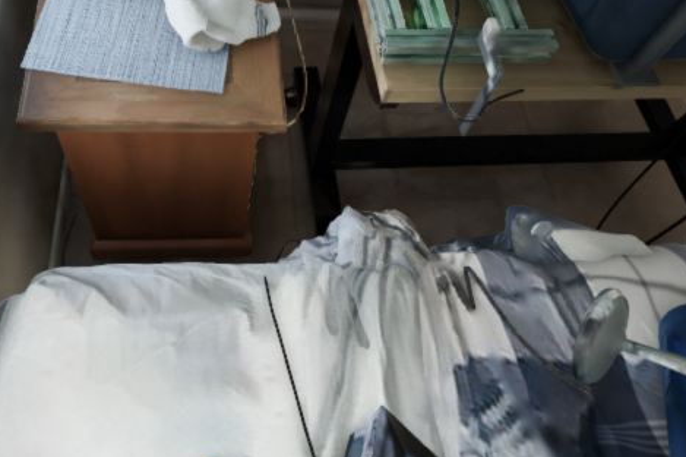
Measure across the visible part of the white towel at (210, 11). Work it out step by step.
Physical span: about 20.0 cm
Endpoints: (164, 0), (277, 29)
Apparent span = sqrt((277 - 164)^2 + (29 - 0)^2) = 117 px
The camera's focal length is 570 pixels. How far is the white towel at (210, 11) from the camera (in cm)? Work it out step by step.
Depth = focal length * physical span / apparent span = 570 * 20.0 / 117 = 97.4 cm
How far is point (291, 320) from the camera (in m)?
0.74
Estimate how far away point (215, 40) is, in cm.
96.8
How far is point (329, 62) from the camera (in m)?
1.26
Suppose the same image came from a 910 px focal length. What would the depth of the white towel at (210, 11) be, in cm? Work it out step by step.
Depth = focal length * physical span / apparent span = 910 * 20.0 / 117 = 155.6 cm
